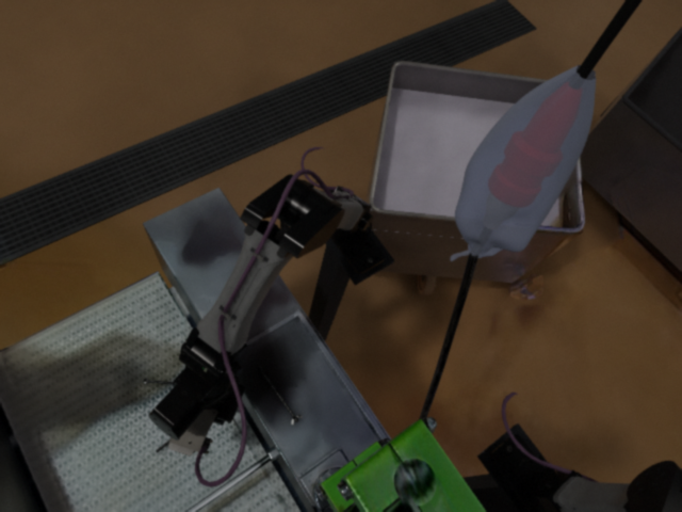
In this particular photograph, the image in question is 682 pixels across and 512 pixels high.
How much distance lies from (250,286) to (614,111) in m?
1.964

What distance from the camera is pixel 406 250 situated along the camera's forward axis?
1.779 meters

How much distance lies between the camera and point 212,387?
73.0 centimetres

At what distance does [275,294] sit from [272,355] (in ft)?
0.410

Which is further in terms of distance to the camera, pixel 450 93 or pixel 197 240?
pixel 450 93

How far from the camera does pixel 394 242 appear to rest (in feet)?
5.659

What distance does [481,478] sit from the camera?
3.723 ft

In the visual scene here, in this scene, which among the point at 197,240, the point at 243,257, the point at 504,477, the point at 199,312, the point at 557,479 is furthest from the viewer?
the point at 197,240

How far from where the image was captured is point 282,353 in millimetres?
964

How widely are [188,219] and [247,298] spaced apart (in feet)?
1.553

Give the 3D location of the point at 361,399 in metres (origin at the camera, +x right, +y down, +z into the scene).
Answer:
(0.039, 0.271, 0.947)

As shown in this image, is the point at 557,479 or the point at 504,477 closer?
the point at 557,479

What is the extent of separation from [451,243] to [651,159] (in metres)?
1.002

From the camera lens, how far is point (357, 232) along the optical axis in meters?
1.018

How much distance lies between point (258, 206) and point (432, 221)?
101.6 cm

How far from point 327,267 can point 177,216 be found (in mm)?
368

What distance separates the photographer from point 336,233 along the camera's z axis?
1028mm

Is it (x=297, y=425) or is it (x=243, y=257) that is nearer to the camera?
(x=243, y=257)

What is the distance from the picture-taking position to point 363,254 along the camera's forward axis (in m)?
1.036

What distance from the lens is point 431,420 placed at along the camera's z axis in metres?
0.462

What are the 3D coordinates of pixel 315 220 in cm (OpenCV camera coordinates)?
(-3.2, -4.6, 64.8)

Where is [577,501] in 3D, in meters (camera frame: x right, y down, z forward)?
(0.326, 0.339, 0.692)

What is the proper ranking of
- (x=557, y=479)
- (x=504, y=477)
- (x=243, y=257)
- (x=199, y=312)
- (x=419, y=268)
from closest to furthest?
1. (x=243, y=257)
2. (x=557, y=479)
3. (x=504, y=477)
4. (x=199, y=312)
5. (x=419, y=268)
